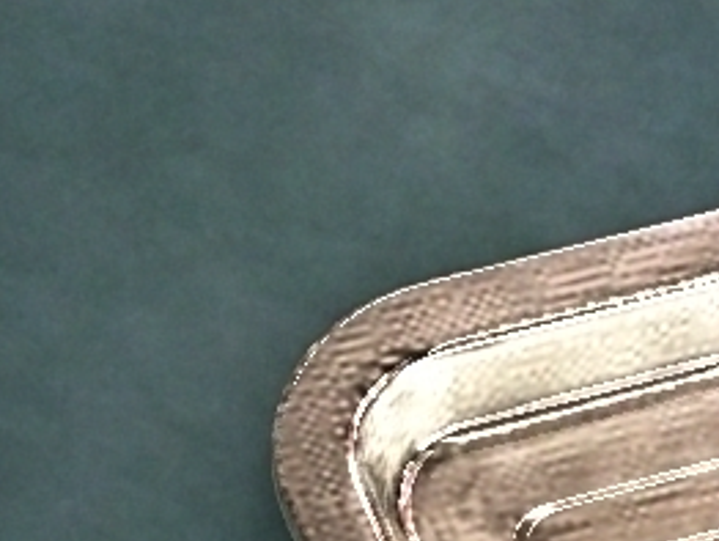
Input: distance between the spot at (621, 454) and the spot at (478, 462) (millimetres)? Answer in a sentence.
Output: distance from the spot at (621, 454) to the spot at (478, 462) is roughly 23 mm
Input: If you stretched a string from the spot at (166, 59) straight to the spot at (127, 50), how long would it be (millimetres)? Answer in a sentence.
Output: The segment joining the spot at (166, 59) and the spot at (127, 50) has a length of 7 mm.
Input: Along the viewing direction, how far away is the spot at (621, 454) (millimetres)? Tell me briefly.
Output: The spot at (621, 454) is at a depth of 683 mm.
